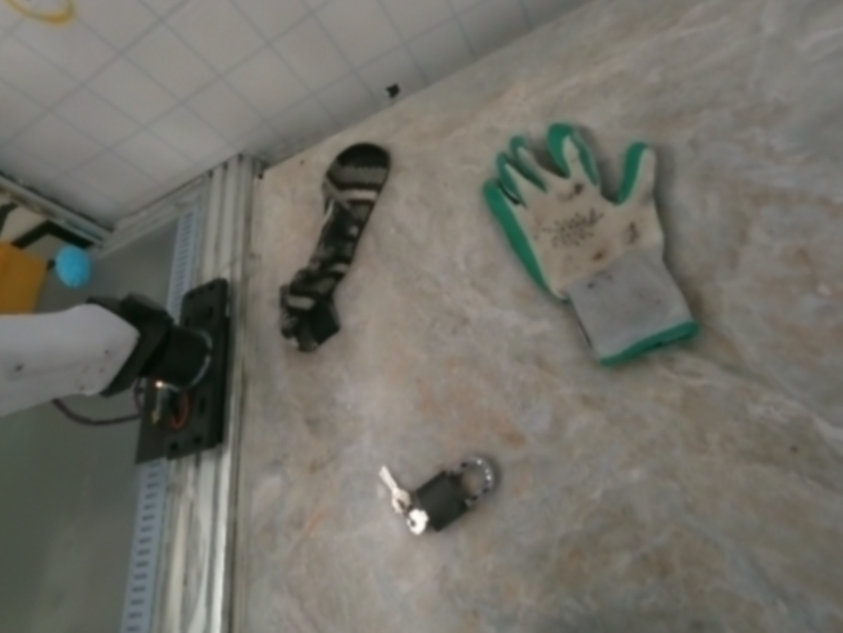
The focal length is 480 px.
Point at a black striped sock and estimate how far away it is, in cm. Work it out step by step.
Pixel: (343, 216)
Edges: (296, 350), (362, 142)
Size in the image = √((362 - 296)² + (350 - 142)²) = 218 px
Physical size ≈ 24.4 cm
Depth = focal length · physical size / size in the image = 480 · 24.4 / 218 = 53.7 cm
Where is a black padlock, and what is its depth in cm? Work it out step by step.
Pixel: (439, 504)
Edges: (424, 512), (490, 468)
Size in the image = √((490 - 424)² + (512 - 468)²) = 79 px
Physical size ≈ 5.9 cm
Depth = focal length · physical size / size in the image = 480 · 5.9 / 79 = 35.8 cm
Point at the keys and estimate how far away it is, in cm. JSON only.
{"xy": [402, 497], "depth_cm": 37.6}
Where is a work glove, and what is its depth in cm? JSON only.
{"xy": [570, 213], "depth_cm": 39.5}
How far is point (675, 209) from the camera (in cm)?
36.7
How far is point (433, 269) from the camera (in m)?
0.456
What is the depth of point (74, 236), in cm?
170.3
